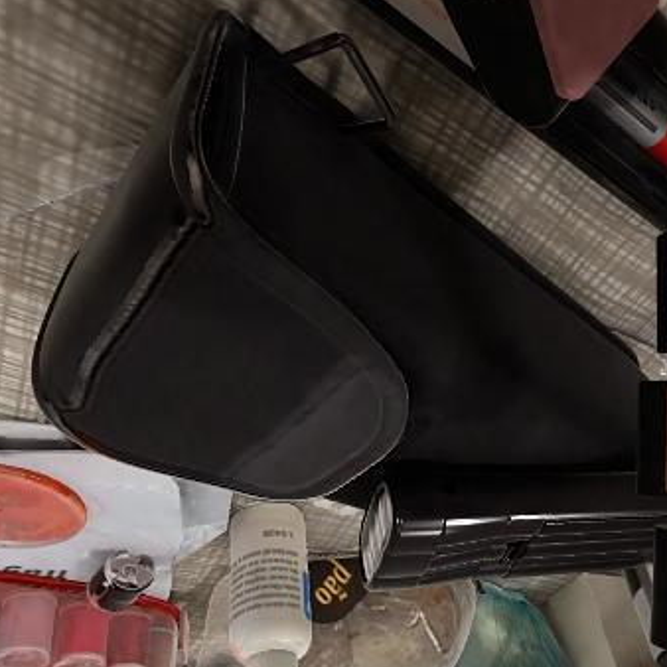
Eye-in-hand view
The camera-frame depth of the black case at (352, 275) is 15.2 centimeters.
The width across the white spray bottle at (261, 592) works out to 3.6 centimeters.
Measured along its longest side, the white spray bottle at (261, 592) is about 7.0 centimeters.
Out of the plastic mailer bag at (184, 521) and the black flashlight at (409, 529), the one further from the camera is the plastic mailer bag.
